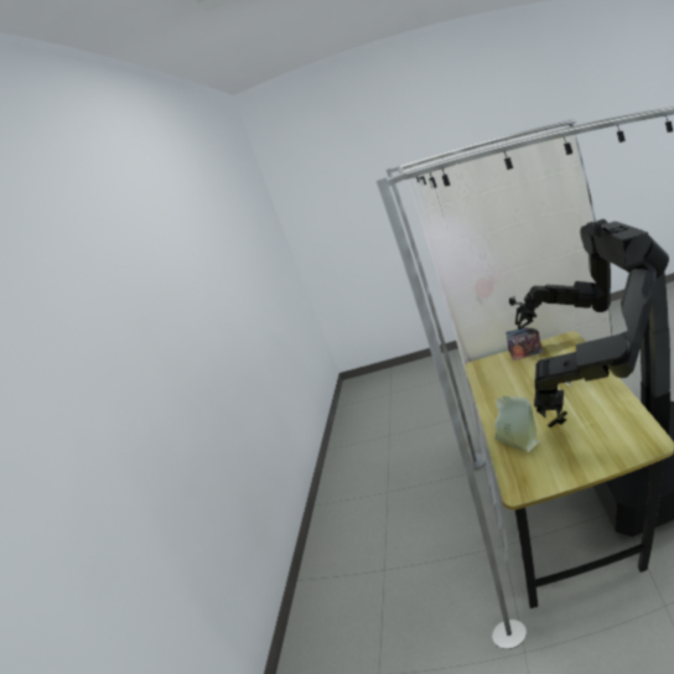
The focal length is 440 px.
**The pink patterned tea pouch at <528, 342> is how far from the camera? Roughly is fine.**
about 1.9 m

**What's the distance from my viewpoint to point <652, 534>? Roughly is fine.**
about 1.2 m

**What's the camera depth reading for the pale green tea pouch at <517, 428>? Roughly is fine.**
about 1.4 m

